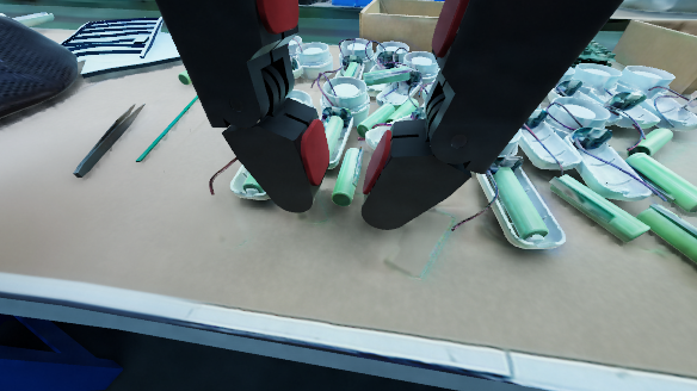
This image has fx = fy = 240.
**Question:** Is the green battery located at (339, 198) nearer than 0.07 m to the camera or not?
**Answer:** no

**Question:** What depth does the camera see the fan located at (605, 180) at? I need it in metres.
**Answer:** Somewhere near 0.171 m.

**Question:** What depth does the camera see the spot at (216, 86) at? I need it in metres.
**Answer:** Estimated at 0.096 m.

**Question:** What's the depth of the spot at (185, 206) in this frame? I need it in metres.
**Answer:** I'd estimate 0.162 m.

**Question:** what depth is the spot at (304, 335) at
I need it in metres.
**Answer:** That's 0.111 m.

**Question:** How much distance separates the camera from the spot at (303, 199)? I need it in metres.
**Answer:** Its depth is about 0.132 m.

**Question:** How far does the spot at (109, 186) lie from the point of view of this shot? I need it in metres.
**Answer:** It's roughly 0.175 m from the lens.

**Question:** How far is the spot at (36, 39) from me, looking through this camera? I need it in metres.
**Answer:** 0.273 m or so.

